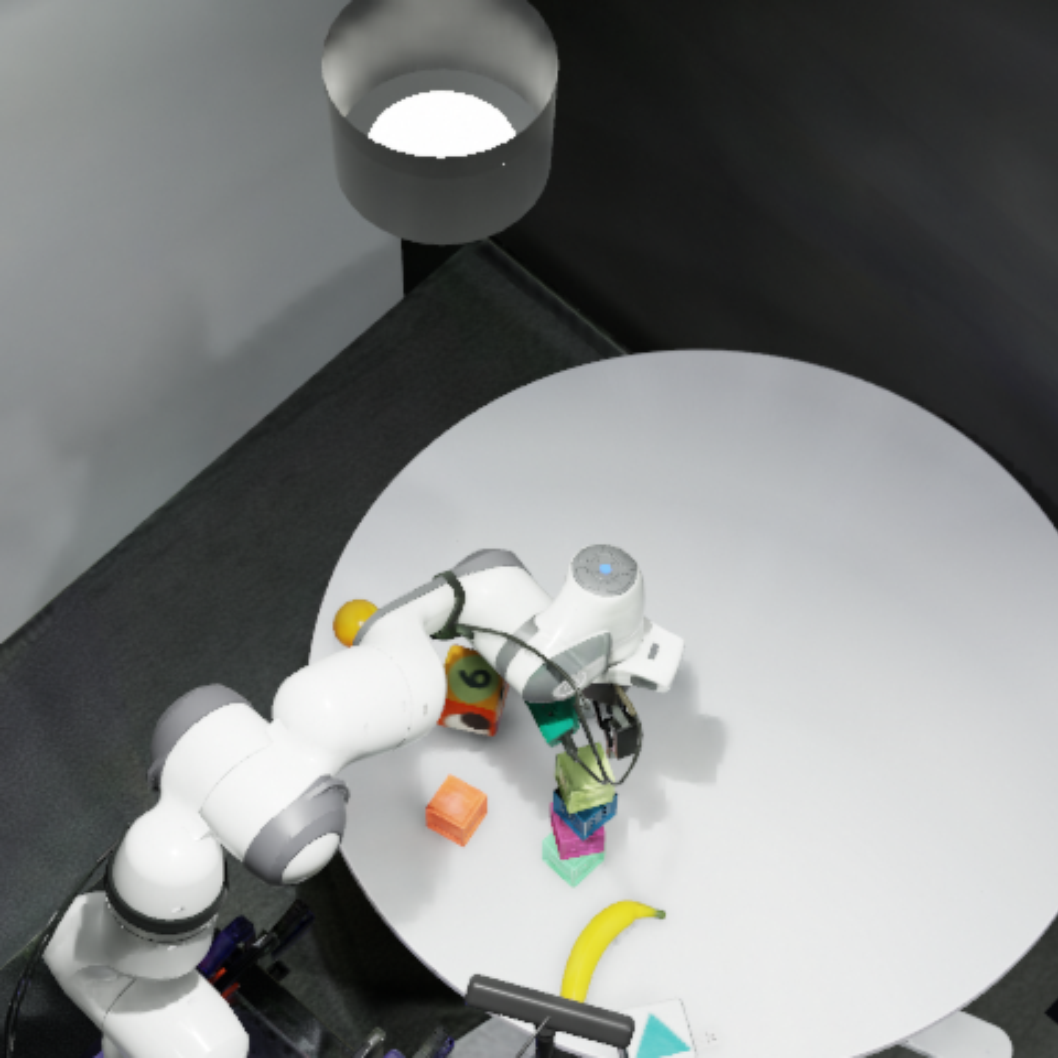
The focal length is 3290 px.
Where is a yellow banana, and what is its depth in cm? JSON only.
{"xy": [605, 933], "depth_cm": 385.0}
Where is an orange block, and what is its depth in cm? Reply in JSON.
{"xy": [457, 799], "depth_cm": 389.8}
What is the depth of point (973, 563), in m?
4.183
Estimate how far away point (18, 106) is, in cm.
395.6
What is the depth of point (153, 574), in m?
4.883
